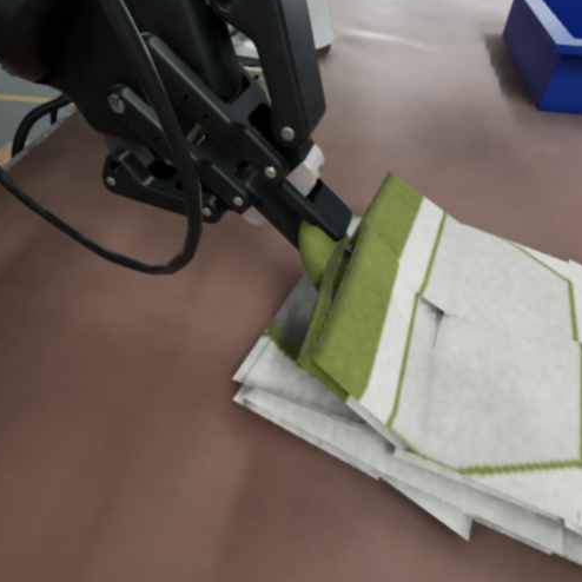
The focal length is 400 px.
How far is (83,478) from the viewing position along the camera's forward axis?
0.20 m

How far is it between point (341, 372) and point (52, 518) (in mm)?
144

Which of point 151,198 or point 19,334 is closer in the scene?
point 151,198

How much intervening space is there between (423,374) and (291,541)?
0.295ft

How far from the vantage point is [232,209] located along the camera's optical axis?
19.0cm

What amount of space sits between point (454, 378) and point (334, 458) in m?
0.07

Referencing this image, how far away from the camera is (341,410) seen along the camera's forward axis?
183mm

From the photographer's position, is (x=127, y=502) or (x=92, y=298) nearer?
(x=127, y=502)

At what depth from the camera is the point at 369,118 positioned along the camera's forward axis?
1.366 feet

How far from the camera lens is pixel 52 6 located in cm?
12.5

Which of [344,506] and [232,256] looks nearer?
[344,506]

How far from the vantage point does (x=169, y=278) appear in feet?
0.90

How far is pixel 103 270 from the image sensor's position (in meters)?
0.28

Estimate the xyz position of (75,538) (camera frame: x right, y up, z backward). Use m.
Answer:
(-0.089, -0.103, -0.182)

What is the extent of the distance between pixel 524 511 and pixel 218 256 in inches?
8.70

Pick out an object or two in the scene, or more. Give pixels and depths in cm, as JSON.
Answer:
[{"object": "hooded sweatshirt", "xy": [435, 316], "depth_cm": 20.3}]

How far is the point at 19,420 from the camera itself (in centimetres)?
21.6

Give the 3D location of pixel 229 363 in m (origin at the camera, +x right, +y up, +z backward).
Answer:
(-0.034, -0.040, -0.232)
